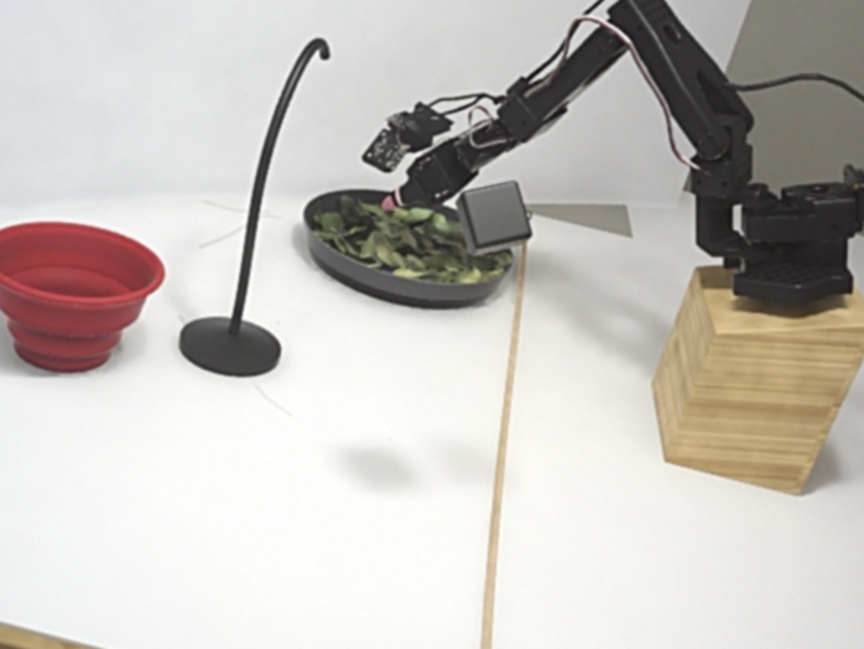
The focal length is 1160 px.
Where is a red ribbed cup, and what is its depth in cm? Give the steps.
Pixel: (49, 283)
Edges: (5, 315), (157, 255)
Size in pixels = √((157 − 5)² + (315 − 255)²) = 163 px
Actual size ≈ 12.6 cm
Distance = focal length × actual size / size in pixels = 1160 × 12.6 / 163 = 89.7 cm
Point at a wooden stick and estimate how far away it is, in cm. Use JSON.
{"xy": [485, 639], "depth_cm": 70.2}
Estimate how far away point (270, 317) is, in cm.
102.2
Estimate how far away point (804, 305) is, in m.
0.917
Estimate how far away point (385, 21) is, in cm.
121.5
